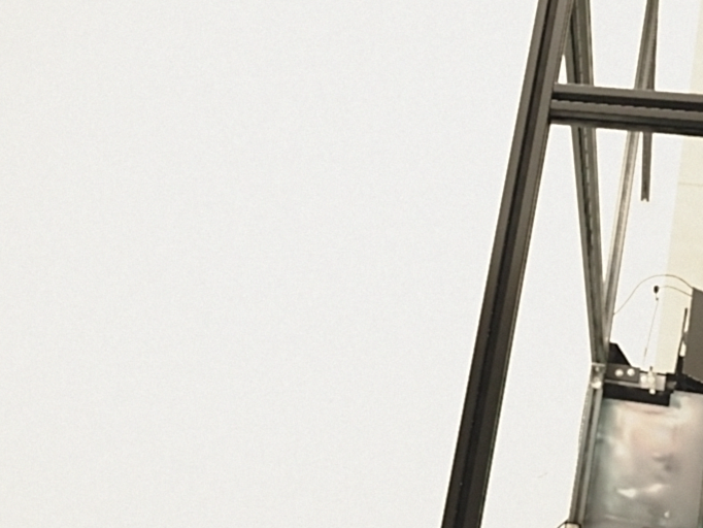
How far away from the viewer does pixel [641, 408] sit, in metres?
Approximately 1.65m

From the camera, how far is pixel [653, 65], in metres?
Approximately 2.04m

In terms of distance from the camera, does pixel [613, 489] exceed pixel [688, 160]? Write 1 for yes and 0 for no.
0

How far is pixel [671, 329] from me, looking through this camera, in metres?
Approximately 2.43m

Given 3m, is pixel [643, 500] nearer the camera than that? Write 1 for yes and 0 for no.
1

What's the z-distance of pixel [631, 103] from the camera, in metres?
Approximately 0.71m

